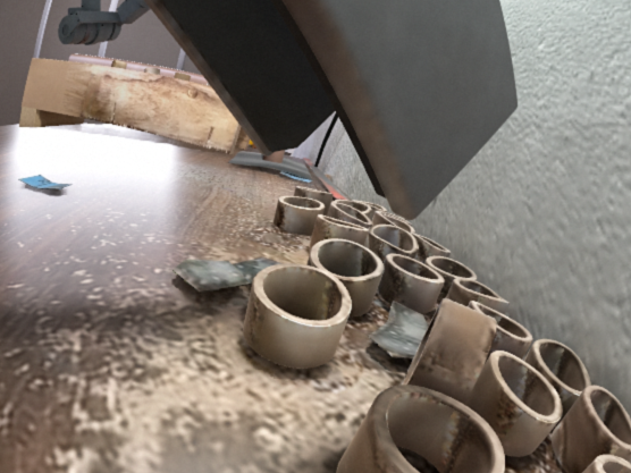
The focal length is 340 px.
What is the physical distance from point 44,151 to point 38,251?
0.189m

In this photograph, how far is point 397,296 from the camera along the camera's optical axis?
9.8cm

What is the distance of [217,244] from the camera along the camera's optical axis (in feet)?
0.363

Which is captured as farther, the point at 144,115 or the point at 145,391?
the point at 144,115

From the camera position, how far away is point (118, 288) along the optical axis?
0.069 metres

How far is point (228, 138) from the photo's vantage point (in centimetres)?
35.1

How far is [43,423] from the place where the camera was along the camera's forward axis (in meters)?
0.031

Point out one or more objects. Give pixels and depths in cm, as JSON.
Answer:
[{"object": "brown ring", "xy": [304, 300], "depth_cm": 7.7}, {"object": "grey scrap", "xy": [409, 332], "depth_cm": 8.2}, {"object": "wooden block", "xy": [94, 84], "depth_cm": 31.1}]

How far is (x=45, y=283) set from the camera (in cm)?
6.1

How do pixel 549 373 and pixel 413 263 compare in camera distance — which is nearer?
pixel 549 373

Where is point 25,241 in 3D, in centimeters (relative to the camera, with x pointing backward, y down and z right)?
(-7.4, 0.0, -8.4)

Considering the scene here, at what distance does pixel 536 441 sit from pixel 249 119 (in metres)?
0.086

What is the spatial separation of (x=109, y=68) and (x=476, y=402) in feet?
1.414

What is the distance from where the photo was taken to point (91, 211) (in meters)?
0.108

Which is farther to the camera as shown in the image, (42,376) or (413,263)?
(413,263)

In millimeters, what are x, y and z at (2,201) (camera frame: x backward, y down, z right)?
(-93, -16, -123)

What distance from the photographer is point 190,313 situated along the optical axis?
0.069 m

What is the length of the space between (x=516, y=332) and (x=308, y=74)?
8.5cm
